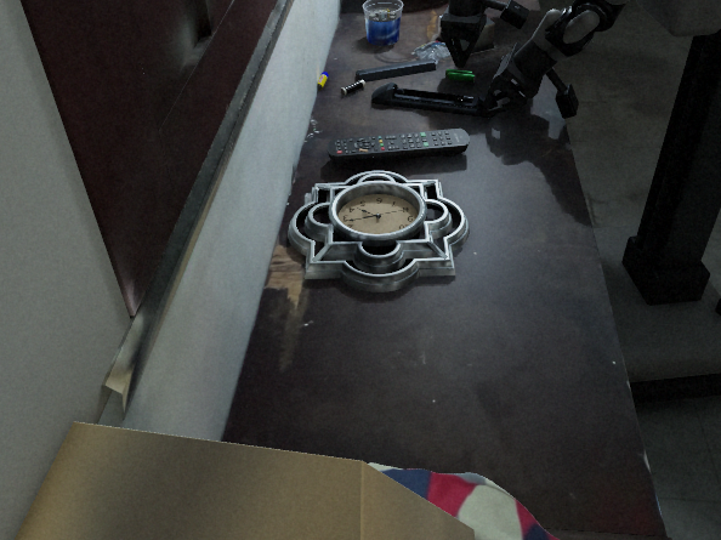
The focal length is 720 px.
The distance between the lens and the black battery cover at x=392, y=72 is 134.4 cm.
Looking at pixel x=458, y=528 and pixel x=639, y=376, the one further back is pixel x=639, y=376.
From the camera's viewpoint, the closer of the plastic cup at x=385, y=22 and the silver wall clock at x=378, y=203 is the silver wall clock.
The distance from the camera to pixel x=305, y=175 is 111.5 cm.
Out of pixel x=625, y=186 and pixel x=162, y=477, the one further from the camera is pixel x=625, y=186.
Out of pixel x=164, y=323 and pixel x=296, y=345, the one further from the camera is pixel x=296, y=345.
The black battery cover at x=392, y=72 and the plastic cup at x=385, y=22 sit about 13.7 cm from each other.
